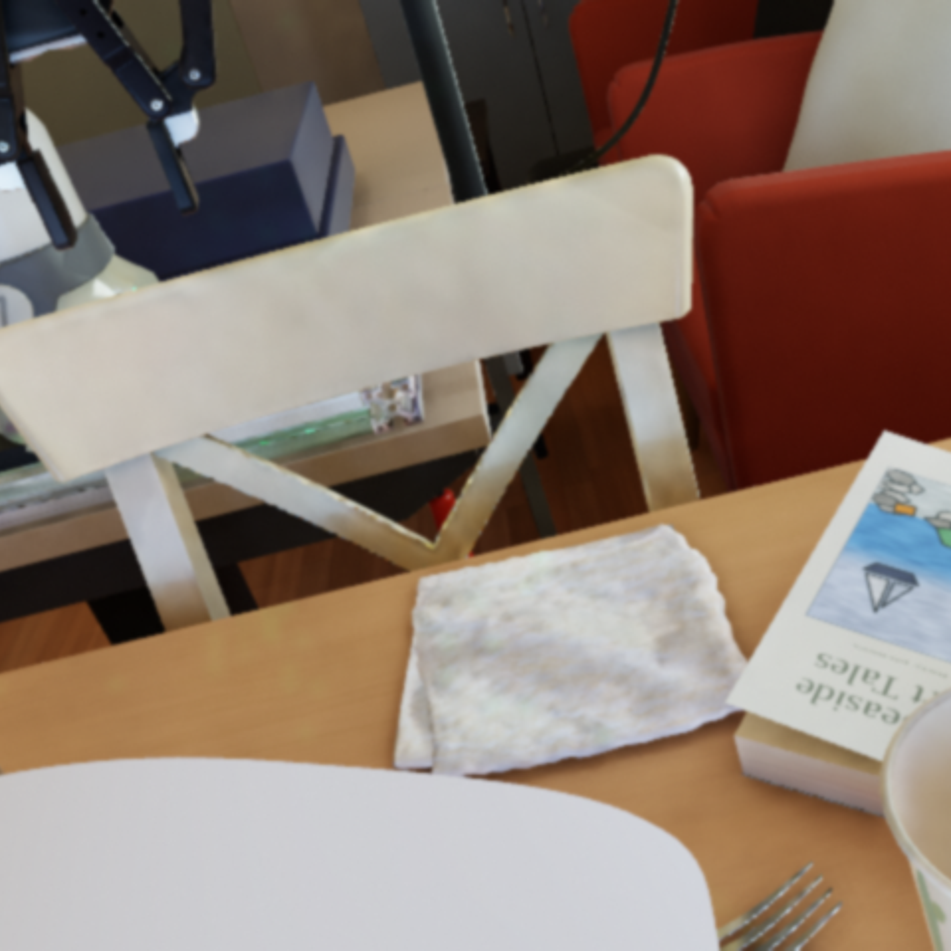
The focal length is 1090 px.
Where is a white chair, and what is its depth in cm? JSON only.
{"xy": [70, 389], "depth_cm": 64.3}
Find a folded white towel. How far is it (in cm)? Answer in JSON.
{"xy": [535, 629], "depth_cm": 55.9}
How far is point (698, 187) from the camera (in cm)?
184.3
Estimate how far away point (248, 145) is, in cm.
112.5
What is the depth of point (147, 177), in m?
1.106
